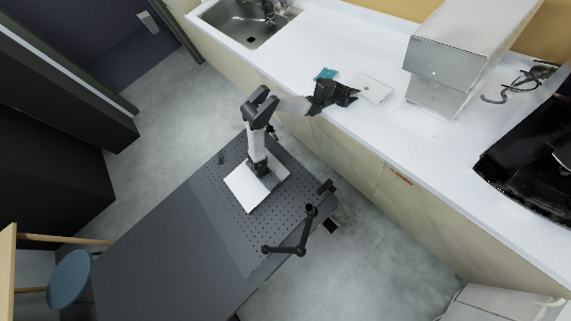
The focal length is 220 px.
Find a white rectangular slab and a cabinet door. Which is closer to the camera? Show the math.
White rectangular slab: at (379, 90), depth ~ 93.8 cm
Cabinet door: at (304, 121), depth ~ 137.4 cm
Depths: 93.8 < 137.4
Answer: white rectangular slab
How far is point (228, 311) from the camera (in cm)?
82.6
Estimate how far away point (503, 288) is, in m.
0.87
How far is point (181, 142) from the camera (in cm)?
232.2
